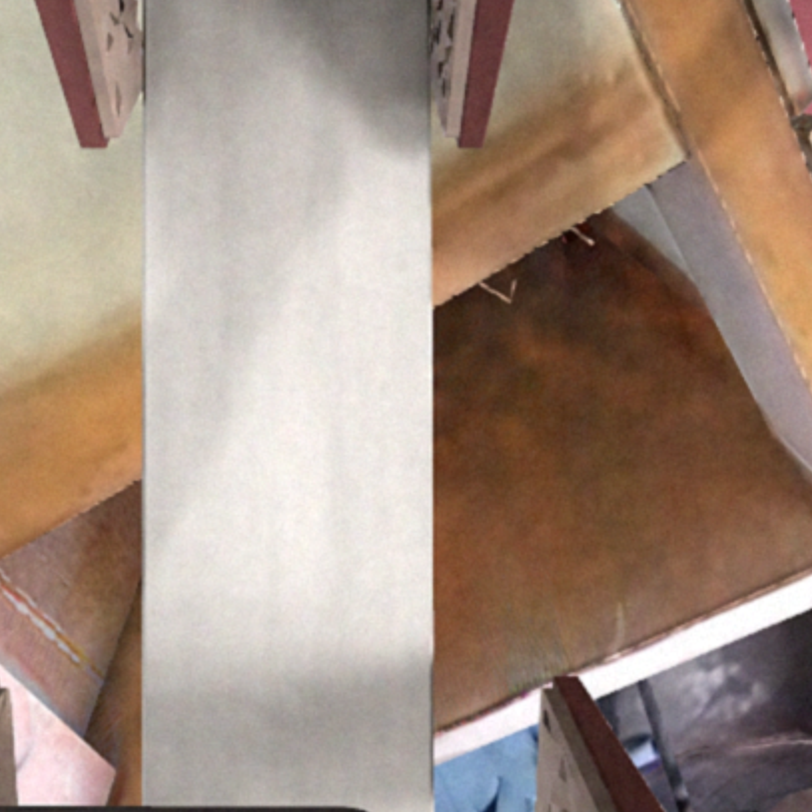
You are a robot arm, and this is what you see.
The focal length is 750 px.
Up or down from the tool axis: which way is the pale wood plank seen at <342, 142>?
up
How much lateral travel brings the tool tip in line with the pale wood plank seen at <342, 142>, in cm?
right: 0.9 cm
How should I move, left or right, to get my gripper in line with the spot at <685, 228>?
right
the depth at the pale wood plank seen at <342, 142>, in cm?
11.7 cm
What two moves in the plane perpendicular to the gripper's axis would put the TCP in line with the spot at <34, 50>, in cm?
left: 6.7 cm and up: 11.8 cm
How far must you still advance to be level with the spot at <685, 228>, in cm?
15.3 cm
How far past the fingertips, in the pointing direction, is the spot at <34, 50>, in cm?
10.2 cm
